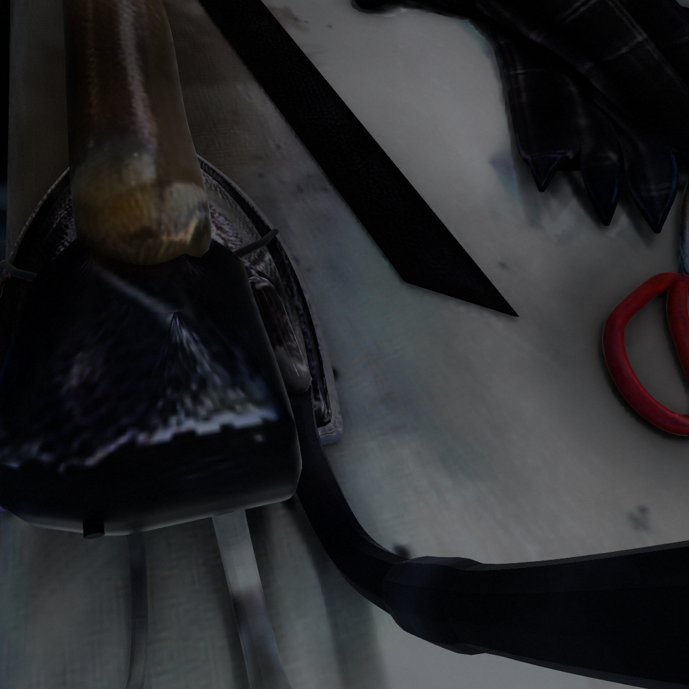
depth of the clothes iron at 114,387
In meters, please. Number only.
0.137
Give me the range from the camera to the dark fabric strip at 361,182. In meters, please. Number only.
0.339
Please tell me whether the spot at pixel 362,157 or the spot at pixel 498,566 is farther from the camera.
spot at pixel 362,157
Find out if the spot at pixel 661,577 is farther than 0.14 m from the camera
Yes or no?
no
Give me the range from the camera to the spot at pixel 610,72. In meters, please. Number only.
0.377
